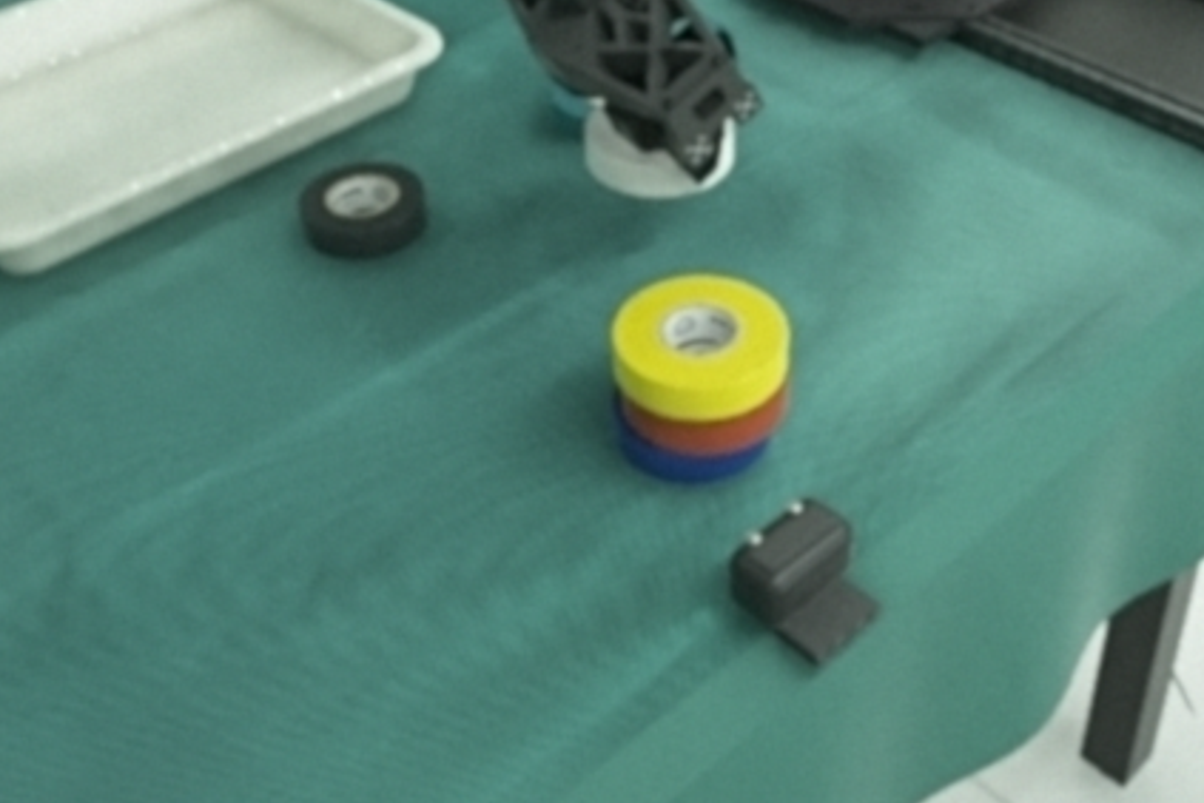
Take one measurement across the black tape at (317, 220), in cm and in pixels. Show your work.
Real span ≈ 6.5 cm
Edge pixels: (299, 219), (426, 203)
Apparent span = sqrt((426 - 299)^2 + (219 - 203)^2) = 128 px
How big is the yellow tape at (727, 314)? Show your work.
Real span ≈ 7.4 cm
Edge pixels: (615, 347), (785, 347)
Apparent span = 785 - 615 = 170 px
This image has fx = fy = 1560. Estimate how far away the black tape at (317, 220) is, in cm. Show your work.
Depth = focal length * real span / apparent span = 1560 * 6.5 / 128 = 79.2 cm
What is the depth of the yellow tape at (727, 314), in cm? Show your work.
Depth = focal length * real span / apparent span = 1560 * 7.4 / 170 = 67.9 cm
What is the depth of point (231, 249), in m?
0.829
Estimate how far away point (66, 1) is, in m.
0.973
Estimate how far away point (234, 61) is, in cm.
98.2
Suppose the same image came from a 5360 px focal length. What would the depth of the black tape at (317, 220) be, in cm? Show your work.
Depth = focal length * real span / apparent span = 5360 * 6.5 / 128 = 272.2 cm
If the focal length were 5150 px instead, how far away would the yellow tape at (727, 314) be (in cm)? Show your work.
Depth = focal length * real span / apparent span = 5150 * 7.4 / 170 = 224.2 cm
